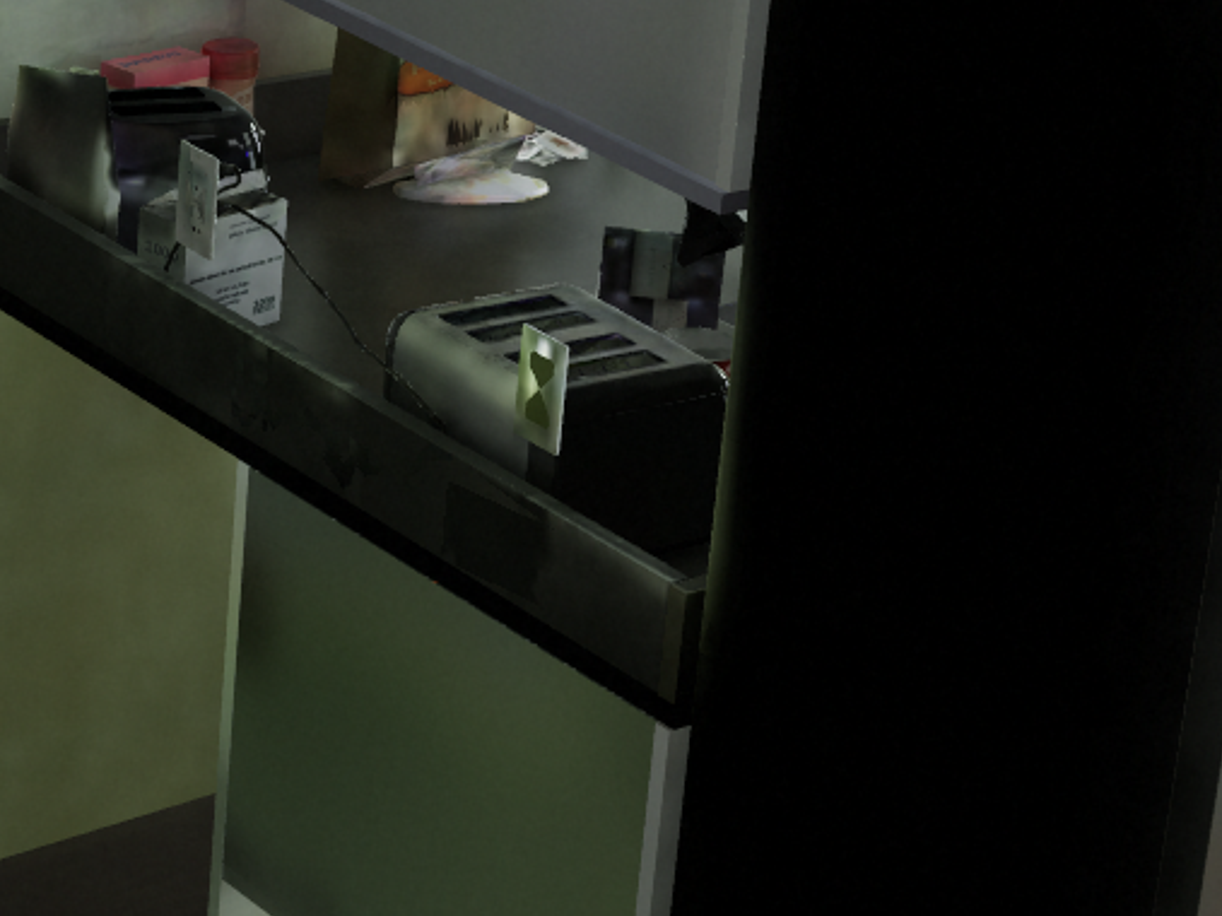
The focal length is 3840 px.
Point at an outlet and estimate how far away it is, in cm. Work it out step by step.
Position in the image: (194, 232)
Edges: (194, 250), (200, 149)
Size in the image = sqrt((200 - 194)**2 + (250 - 149)**2) = 101 px
Physical size ~ 10.6 cm
Distance from the camera = focal length * physical size / size in the image = 3840 * 10.6 / 101 = 403.0 cm
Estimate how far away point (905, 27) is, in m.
3.111
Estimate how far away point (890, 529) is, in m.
3.209
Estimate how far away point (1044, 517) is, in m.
3.077
